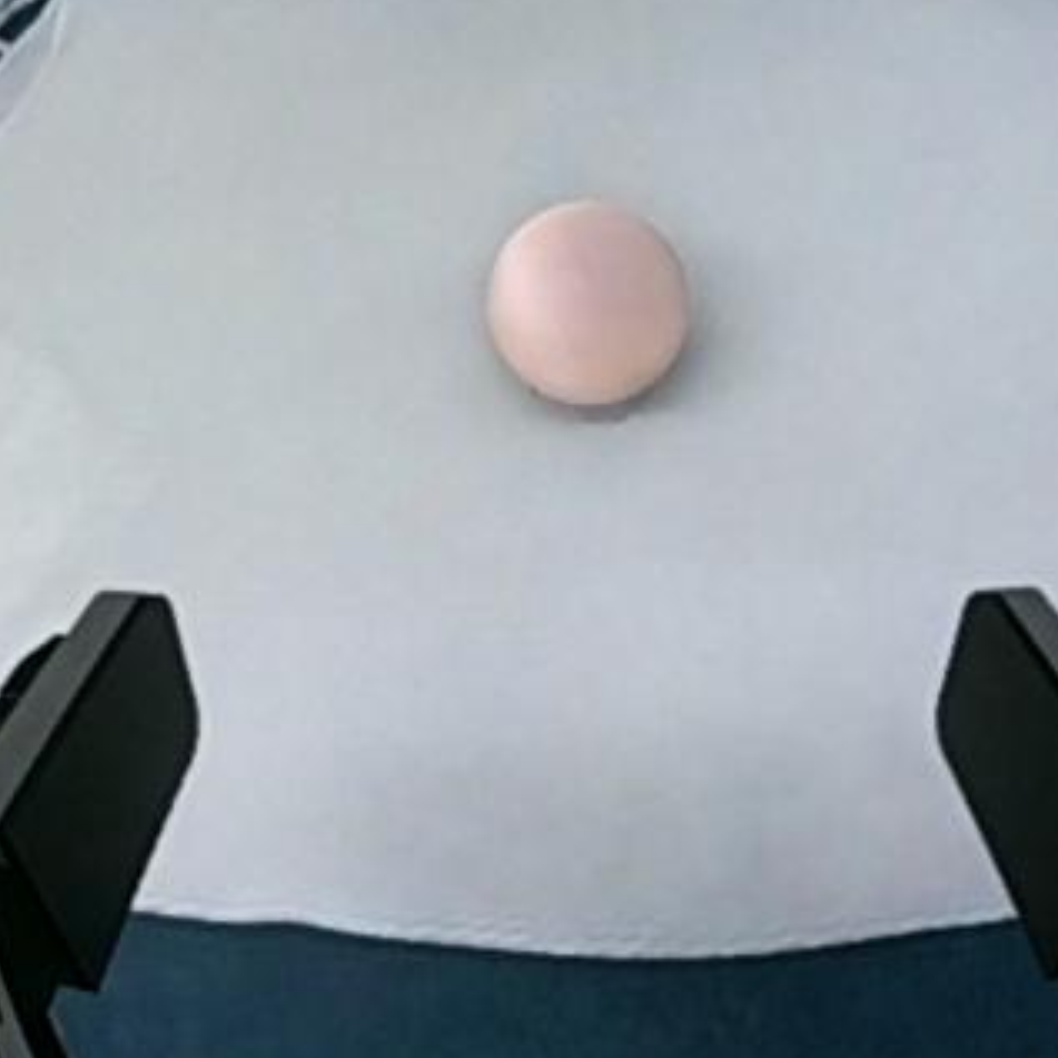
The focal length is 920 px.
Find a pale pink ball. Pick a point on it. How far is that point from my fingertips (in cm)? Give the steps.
Where the fingertips would meet: pixel (571, 640), depth ≈ 9.8 cm
Pale pink ball: pixel (569, 295), depth ≈ 24.7 cm
Forward = object depth - fingertip depth = 24.7 - 9.8 = 14.9 cm
Right of the fingertips ≈ 0.3 cm
Down from the fingertips ≈ -5.6 cm
Straight-line distance = √(forward² + right² + down²) = √(14.9² + 0.3² + (-5.6)²) = 15.9 cm
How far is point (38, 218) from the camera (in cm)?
35.0
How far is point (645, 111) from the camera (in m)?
0.33
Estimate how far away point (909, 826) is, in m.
0.24
